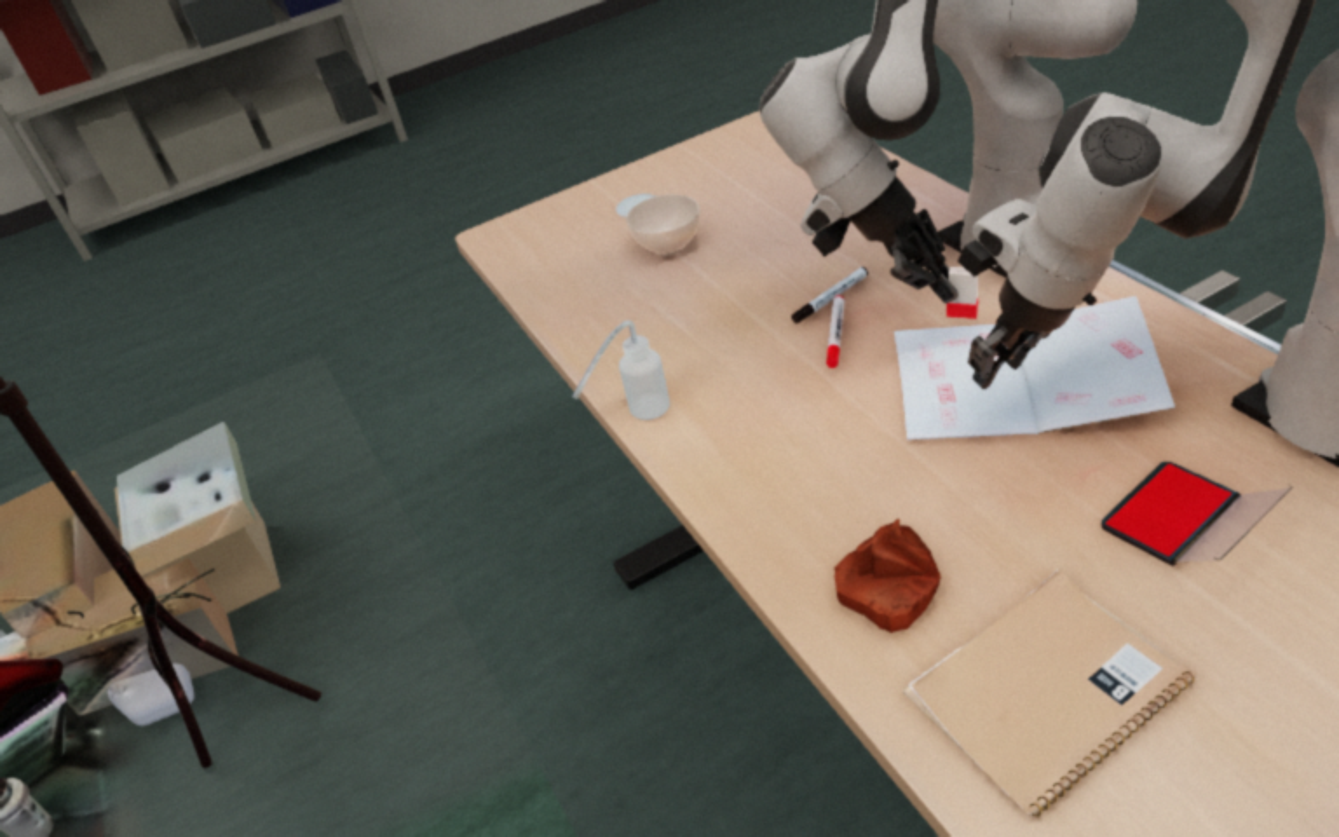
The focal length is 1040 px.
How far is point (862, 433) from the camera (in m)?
1.26
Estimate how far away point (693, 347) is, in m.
1.44
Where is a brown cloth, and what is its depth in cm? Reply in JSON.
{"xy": [888, 578], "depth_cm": 104.9}
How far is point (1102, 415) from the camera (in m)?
1.18
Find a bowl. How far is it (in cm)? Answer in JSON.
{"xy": [670, 234], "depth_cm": 157.8}
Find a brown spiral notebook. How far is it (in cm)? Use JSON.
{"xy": [1073, 666], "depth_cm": 95.9}
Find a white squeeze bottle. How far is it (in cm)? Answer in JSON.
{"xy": [644, 379], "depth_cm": 129.4}
